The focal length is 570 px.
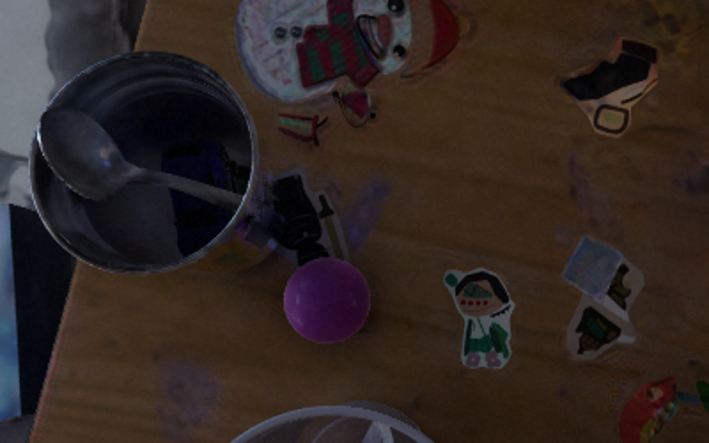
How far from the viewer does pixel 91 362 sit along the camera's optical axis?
361mm

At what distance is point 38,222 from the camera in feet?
3.067

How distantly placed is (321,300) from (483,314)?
0.104 m

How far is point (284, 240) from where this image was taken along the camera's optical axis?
14.34 inches

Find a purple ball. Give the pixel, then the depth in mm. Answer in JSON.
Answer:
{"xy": [335, 296], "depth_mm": 307}

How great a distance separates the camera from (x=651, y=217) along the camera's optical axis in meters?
0.345

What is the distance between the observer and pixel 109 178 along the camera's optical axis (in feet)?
0.849

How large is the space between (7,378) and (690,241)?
0.870 meters

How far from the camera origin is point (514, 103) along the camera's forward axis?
0.367 metres

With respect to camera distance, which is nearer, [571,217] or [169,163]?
[169,163]

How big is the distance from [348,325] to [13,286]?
0.729 meters

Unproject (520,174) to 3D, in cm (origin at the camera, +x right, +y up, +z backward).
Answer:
(10.6, 3.0, -35.8)

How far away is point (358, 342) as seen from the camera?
1.140 feet

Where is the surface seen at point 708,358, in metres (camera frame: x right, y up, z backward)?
(0.215, -0.083, -0.325)

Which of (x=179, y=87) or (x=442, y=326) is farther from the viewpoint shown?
(x=442, y=326)

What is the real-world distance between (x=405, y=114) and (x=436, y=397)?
0.589ft

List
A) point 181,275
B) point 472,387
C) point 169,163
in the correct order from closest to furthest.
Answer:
point 169,163 → point 472,387 → point 181,275

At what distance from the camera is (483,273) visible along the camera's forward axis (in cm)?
34.8

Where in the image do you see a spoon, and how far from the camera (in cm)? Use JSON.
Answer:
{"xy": [93, 155], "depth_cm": 25.5}
